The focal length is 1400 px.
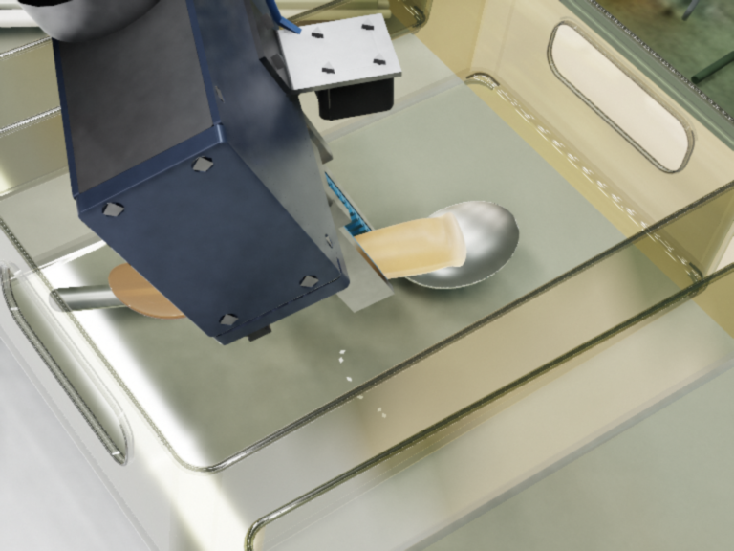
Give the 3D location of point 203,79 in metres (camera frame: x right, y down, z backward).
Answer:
(-0.041, -0.049, -0.348)

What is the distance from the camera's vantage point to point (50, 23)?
1.221 feet

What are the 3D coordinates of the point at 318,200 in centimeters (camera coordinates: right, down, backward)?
(-1.4, -2.1, -39.9)

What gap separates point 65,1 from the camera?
36.2 centimetres

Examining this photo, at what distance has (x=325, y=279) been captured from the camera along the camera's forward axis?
15.18 inches

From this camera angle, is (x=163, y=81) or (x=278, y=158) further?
(x=278, y=158)

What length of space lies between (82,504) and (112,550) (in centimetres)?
2.1

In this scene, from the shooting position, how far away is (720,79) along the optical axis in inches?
64.44

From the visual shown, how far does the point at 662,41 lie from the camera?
1.672m

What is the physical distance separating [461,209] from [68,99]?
23.1cm

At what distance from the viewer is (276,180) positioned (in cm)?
36.4

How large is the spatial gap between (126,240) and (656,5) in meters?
1.461

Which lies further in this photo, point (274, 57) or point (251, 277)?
point (274, 57)

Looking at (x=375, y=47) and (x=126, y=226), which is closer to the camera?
(x=126, y=226)

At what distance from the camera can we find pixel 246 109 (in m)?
0.367

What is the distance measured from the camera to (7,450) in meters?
0.489

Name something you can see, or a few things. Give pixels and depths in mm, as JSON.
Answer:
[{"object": "tan utensil", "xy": [403, 249], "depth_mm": 505}]

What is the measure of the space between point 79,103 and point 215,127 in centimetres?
4.7
